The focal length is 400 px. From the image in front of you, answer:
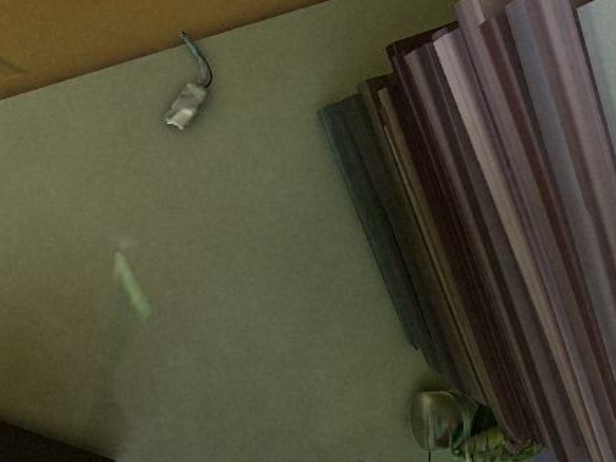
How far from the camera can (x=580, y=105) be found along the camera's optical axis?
144mm

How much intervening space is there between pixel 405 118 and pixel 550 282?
0.456 ft

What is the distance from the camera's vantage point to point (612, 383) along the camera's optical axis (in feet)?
0.65

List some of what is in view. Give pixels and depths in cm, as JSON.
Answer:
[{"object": "small transparent jar", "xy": [441, 409], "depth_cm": 44.1}, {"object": "small connector", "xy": [192, 97], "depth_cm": 37.5}]

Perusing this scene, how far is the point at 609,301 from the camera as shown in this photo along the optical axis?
176 mm

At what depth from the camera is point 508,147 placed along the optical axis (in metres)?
0.19

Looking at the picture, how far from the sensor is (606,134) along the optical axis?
14.1cm

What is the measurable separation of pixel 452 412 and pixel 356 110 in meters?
0.34

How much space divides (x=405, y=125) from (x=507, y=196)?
0.09 metres

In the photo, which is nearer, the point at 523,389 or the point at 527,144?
the point at 527,144

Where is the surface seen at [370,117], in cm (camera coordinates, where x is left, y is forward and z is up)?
(-5.3, 32.4, 9.5)

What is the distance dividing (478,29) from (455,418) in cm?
40.7

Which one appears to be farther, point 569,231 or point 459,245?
point 459,245

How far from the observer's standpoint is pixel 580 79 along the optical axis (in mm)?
139

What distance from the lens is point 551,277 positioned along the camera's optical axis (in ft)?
0.68

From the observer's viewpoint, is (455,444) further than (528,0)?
Yes

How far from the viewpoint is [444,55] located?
20.0 cm

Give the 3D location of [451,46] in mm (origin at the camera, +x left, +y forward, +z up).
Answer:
(-73, 192, 94)
